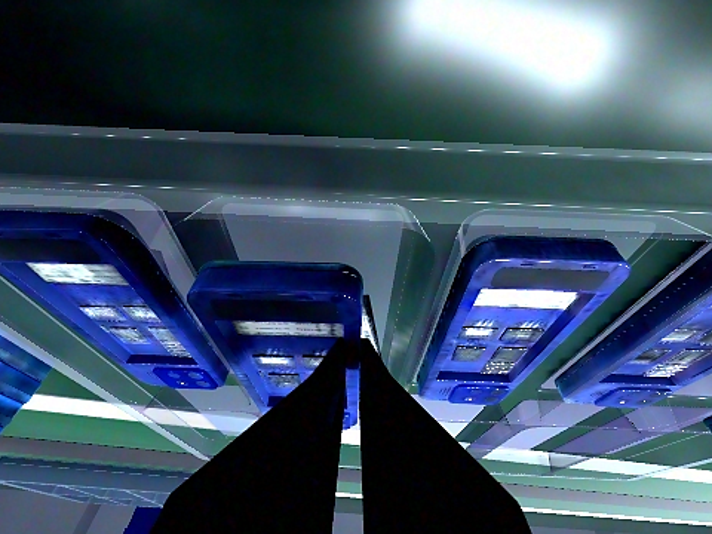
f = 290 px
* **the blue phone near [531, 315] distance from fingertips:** 8 cm
